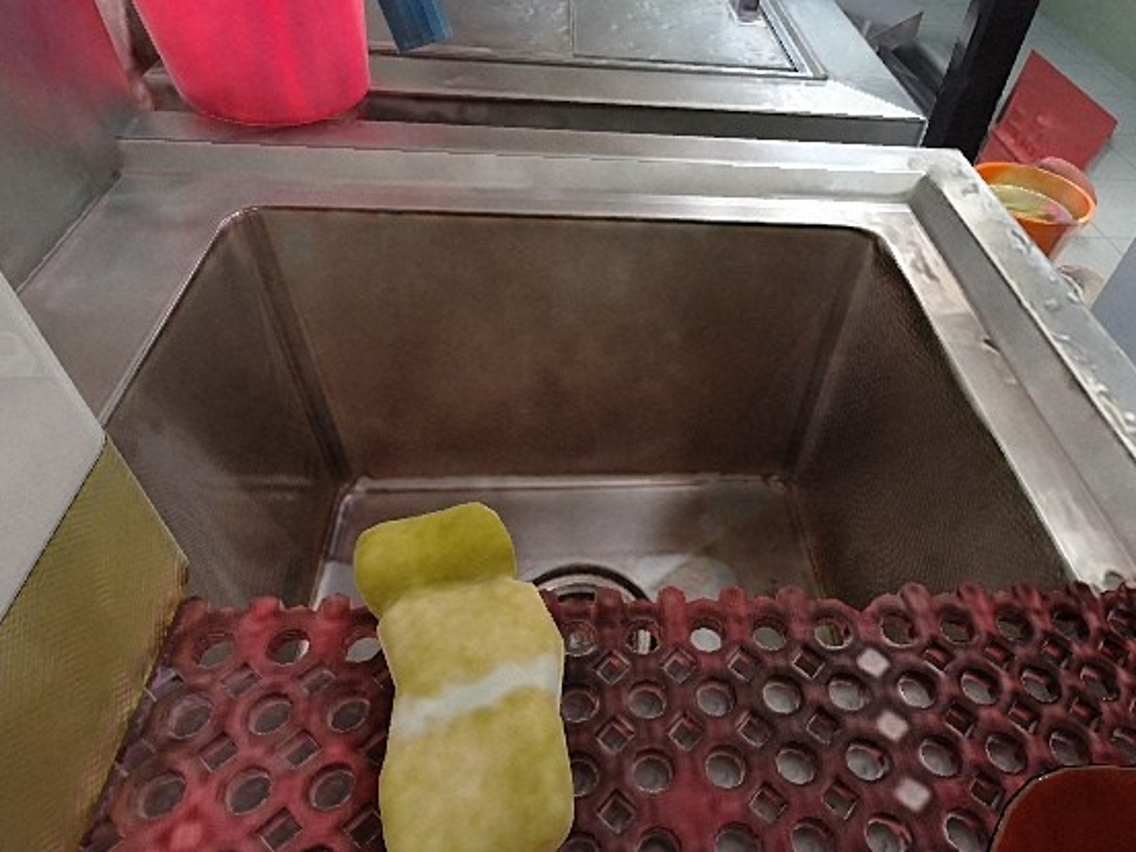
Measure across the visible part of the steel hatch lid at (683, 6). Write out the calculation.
Real span ≈ 18.1 cm
Edge pixels: (572, 0), (763, 12)
Span in pixels = √((763 − 572)² + (12 − 0)²) = 191 px
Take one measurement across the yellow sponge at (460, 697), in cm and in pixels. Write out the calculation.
Real span ≈ 4.6 cm
Edge pixels: (393, 705), (561, 687)
Span in pixels = √((561 − 393)² + (705 − 687)²) = 169 px
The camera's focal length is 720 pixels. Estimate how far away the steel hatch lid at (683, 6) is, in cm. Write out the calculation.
Distance from the camera = focal length × real span / span in pixels = 720 × 18.1 / 191 = 68.2 cm
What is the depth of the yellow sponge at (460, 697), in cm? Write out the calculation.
Distance from the camera = focal length × real span / span in pixels = 720 × 4.6 / 169 = 19.6 cm
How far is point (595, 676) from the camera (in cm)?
24.2
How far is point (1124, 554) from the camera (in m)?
0.310
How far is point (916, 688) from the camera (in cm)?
25.9
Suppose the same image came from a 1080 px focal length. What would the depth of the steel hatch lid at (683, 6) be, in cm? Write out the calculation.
Distance from the camera = focal length × real span / span in pixels = 1080 × 18.1 / 191 = 102.3 cm
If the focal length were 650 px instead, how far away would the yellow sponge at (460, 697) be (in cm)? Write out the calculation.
Distance from the camera = focal length × real span / span in pixels = 650 × 4.6 / 169 = 17.7 cm
